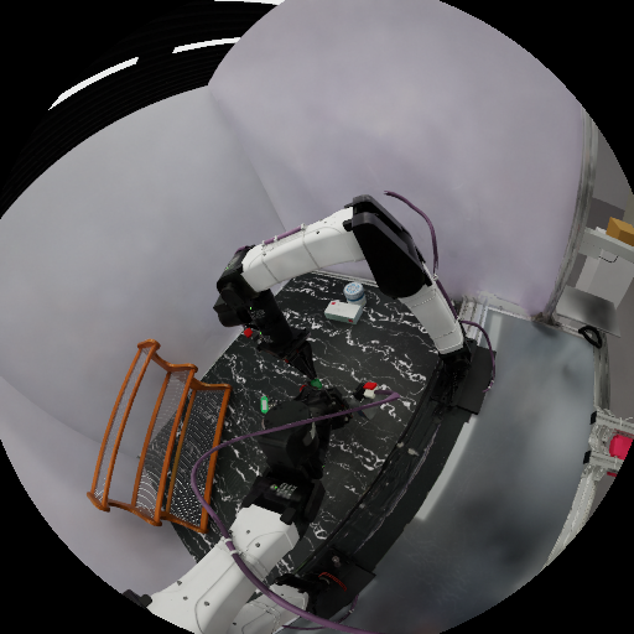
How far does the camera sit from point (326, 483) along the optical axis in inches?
17.67

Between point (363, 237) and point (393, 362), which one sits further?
point (393, 362)

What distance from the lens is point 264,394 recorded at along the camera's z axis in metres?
0.680

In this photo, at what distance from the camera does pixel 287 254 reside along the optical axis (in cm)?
30.0

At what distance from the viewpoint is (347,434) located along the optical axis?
519 millimetres

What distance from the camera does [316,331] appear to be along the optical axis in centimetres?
78.2

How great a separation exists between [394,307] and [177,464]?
0.888 m

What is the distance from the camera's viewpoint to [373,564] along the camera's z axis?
28.1 cm

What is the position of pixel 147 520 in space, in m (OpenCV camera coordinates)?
(-0.410, 0.494, 0.301)

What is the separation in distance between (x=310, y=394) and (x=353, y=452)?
205mm

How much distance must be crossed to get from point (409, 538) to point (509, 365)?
481 mm

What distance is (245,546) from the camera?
0.452ft

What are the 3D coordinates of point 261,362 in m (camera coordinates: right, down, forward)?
(-0.188, 0.154, 0.772)

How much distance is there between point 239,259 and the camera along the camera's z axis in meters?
0.346

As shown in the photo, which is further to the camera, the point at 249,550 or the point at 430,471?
the point at 430,471

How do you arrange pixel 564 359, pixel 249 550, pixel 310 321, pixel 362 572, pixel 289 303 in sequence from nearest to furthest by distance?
pixel 249 550 < pixel 362 572 < pixel 564 359 < pixel 310 321 < pixel 289 303

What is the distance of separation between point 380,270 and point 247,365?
64.6 centimetres

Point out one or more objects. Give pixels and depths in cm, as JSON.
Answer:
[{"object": "brown wooden rack", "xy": [214, 406], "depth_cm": 68.0}]
